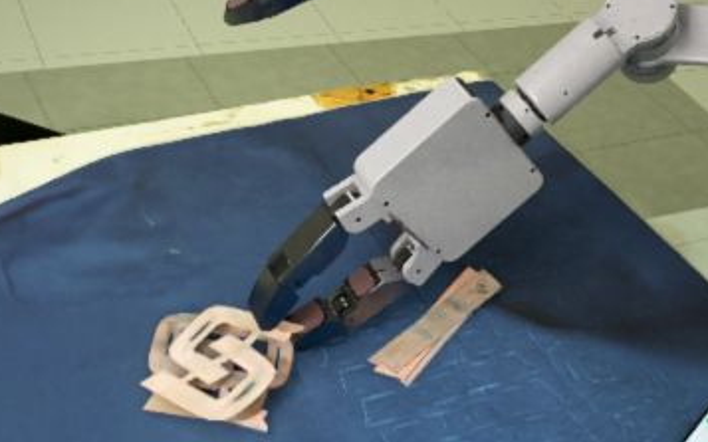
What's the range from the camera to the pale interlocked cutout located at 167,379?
around 94.2 cm
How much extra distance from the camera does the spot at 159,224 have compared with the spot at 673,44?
around 18.7 cm
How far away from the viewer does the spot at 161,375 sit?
around 94.7 cm
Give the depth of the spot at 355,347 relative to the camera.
around 100.8 cm
